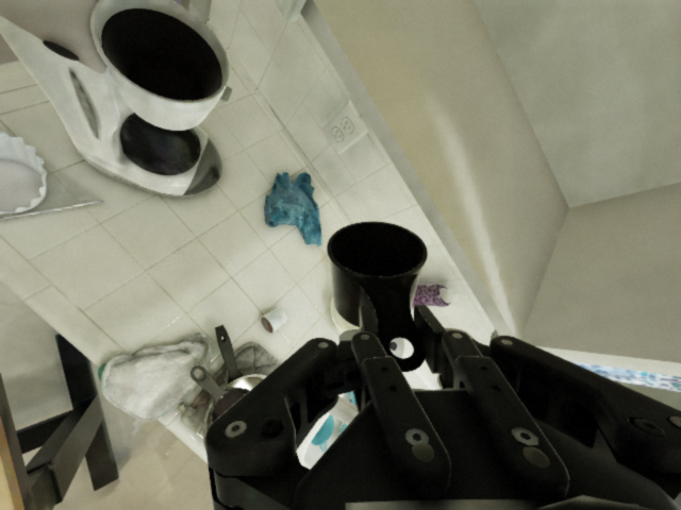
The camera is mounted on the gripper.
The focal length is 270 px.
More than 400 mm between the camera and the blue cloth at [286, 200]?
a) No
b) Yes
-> b
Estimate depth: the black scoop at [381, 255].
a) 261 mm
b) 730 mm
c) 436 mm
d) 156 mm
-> a
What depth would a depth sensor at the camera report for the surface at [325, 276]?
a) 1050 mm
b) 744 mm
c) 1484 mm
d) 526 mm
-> b
